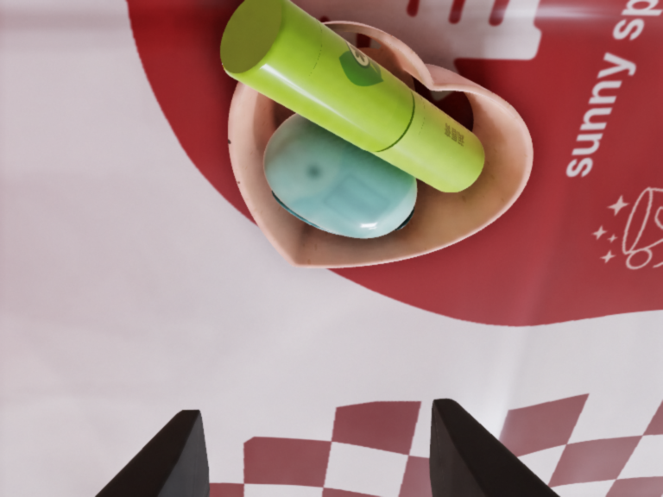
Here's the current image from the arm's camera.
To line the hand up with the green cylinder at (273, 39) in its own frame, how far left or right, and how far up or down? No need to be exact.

The alignment correction needed for the green cylinder at (273, 39) in the tool frame is 1 cm left and 5 cm up.

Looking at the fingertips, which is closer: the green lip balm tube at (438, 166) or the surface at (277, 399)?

Between the green lip balm tube at (438, 166) and the surface at (277, 399), the end effector is closest to the green lip balm tube at (438, 166).

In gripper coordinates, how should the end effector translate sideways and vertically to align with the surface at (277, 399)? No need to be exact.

In the gripper's frame, pointing the fingers straight at the surface at (277, 399) calls for a shift of 1 cm left and 10 cm down.

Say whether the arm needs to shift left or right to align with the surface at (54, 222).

Aligning the TCP with the surface at (54, 222) requires a shift to the left.

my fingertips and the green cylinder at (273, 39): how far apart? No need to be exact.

Straight-line range from the fingertips to the green cylinder at (273, 39): 7 cm.

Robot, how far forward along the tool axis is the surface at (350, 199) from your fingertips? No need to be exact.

Along the tool axis, the surface at (350, 199) sits beyond the tool tip by 8 cm.

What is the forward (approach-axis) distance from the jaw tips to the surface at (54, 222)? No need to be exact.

The approach-axis offset between the TCP and the surface at (54, 222) is 11 cm.

